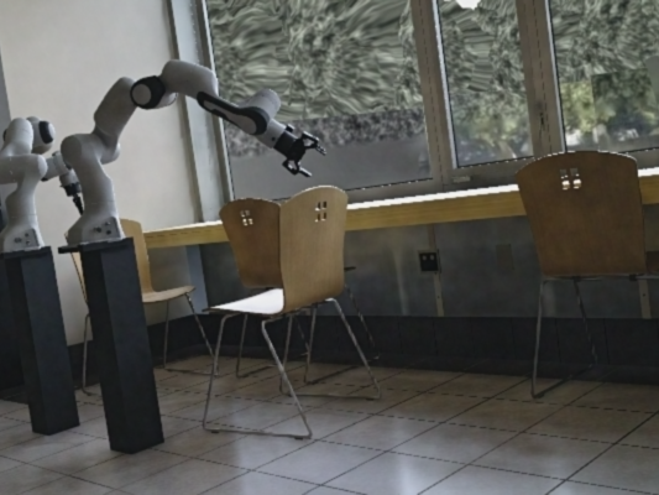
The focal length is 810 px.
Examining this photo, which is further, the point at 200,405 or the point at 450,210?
the point at 200,405

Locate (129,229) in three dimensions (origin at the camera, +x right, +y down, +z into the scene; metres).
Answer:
(-1.032, -0.092, 4.165)

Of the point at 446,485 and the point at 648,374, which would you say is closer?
the point at 446,485

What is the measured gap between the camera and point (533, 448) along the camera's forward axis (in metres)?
2.374

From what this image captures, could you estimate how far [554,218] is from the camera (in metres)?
2.728

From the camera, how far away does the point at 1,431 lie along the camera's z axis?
3.446 m

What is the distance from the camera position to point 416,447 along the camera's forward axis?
2523 millimetres

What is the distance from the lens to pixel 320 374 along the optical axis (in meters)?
3.712

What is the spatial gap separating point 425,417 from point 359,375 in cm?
79.1

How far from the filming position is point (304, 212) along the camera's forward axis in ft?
9.191

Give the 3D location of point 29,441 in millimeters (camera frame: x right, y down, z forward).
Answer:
(-1200, 773, 3222)

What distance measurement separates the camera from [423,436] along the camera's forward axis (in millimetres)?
2622

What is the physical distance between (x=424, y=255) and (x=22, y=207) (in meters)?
1.749

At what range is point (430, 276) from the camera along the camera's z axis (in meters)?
3.729

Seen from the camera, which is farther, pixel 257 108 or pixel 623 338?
pixel 623 338

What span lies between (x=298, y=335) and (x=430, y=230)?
1091 millimetres

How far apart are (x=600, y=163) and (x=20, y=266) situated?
2.210 m
